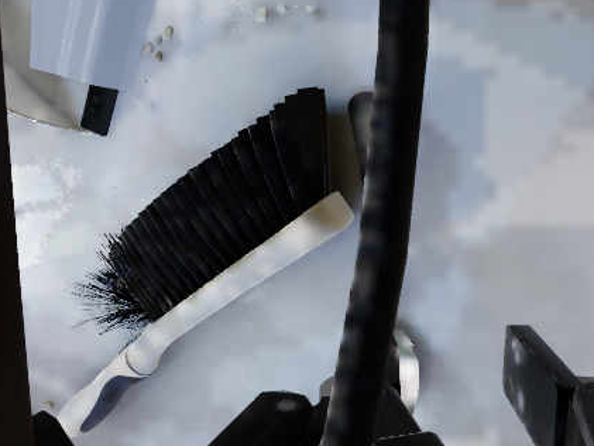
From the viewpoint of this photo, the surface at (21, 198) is 41 centimetres away.
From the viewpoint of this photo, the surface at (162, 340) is 32 centimetres away.
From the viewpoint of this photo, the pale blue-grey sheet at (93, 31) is 32 centimetres away.
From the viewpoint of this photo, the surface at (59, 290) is 40 centimetres away.
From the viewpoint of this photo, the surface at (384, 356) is 5 centimetres away.
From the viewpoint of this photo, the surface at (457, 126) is 24 centimetres away.
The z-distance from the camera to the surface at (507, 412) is 25 centimetres.
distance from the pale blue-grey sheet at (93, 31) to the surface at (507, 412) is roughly 31 centimetres
